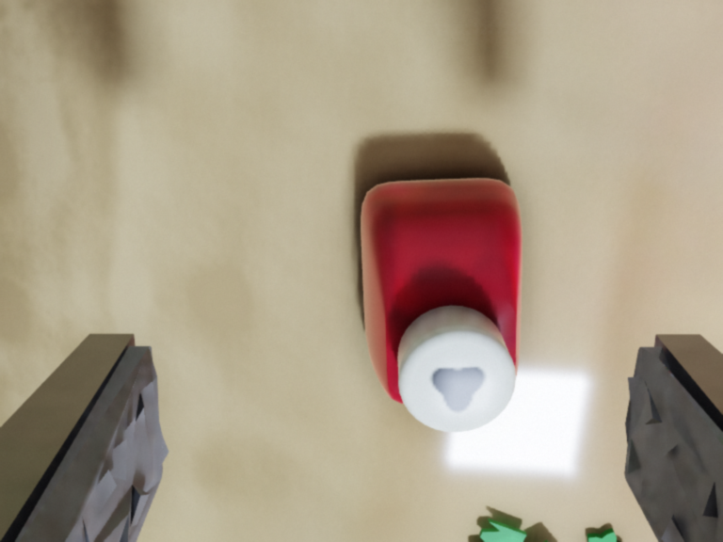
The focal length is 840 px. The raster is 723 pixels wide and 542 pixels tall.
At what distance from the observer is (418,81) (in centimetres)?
12.7

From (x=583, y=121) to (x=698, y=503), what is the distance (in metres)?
0.08

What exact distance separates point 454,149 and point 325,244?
2.6cm

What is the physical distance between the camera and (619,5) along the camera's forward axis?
123 mm

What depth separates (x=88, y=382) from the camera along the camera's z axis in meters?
0.07

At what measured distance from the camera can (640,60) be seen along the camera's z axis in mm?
126

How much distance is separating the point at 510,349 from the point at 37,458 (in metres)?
0.07

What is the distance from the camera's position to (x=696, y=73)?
0.416 feet

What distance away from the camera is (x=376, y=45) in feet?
0.41

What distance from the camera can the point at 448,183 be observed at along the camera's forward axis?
0.414 ft

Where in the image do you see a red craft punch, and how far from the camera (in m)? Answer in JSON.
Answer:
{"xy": [438, 366], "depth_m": 0.108}

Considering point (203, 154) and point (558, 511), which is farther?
point (558, 511)

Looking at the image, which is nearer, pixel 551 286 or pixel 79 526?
pixel 79 526

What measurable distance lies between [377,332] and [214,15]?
0.05m

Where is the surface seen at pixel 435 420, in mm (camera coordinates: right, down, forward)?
(10, 20, 111)

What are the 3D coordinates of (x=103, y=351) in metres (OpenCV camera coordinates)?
(-0.024, 0.008, 0.079)

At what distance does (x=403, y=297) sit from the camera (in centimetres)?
11.6

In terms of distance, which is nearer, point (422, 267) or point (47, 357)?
point (422, 267)
